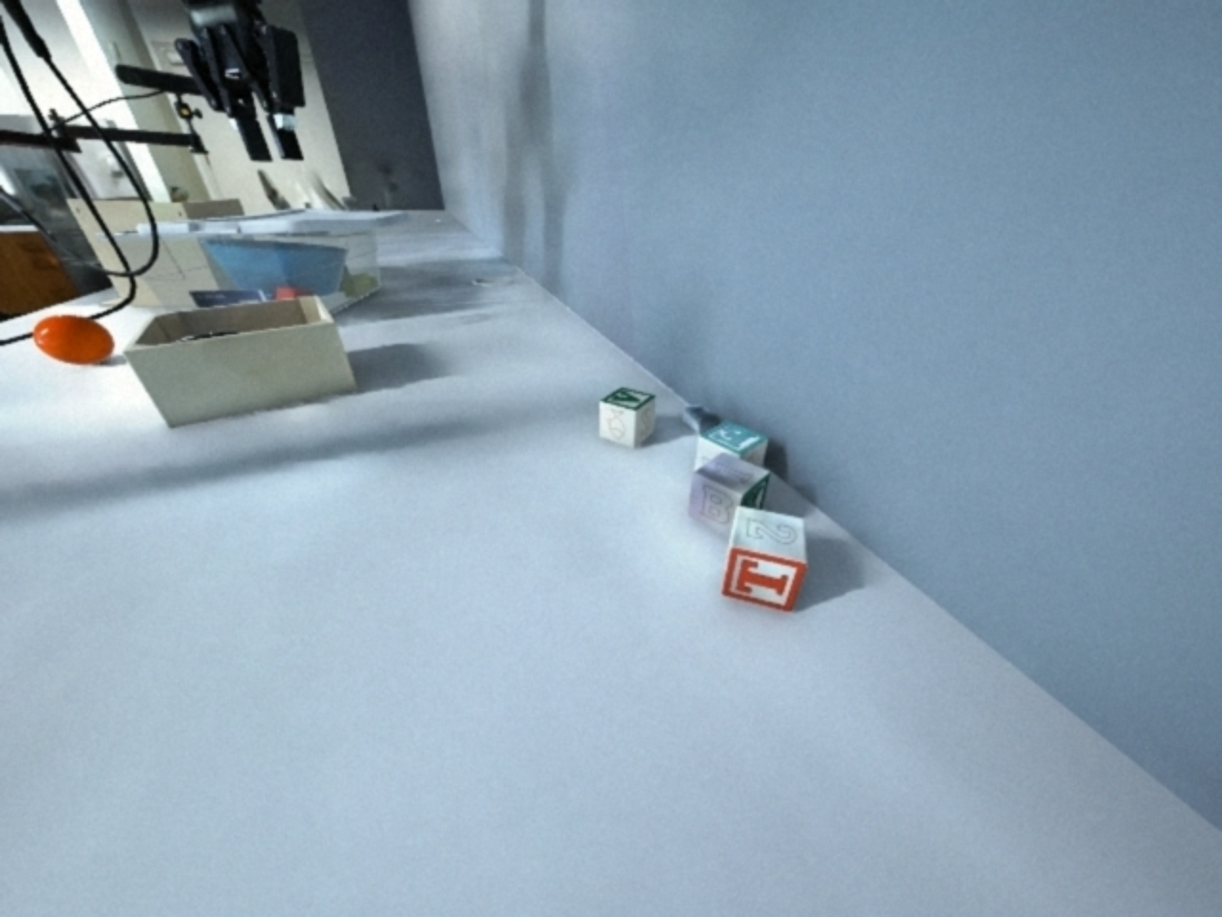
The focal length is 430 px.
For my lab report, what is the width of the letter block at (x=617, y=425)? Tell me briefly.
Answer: About 4.0 centimeters, judging by the image.
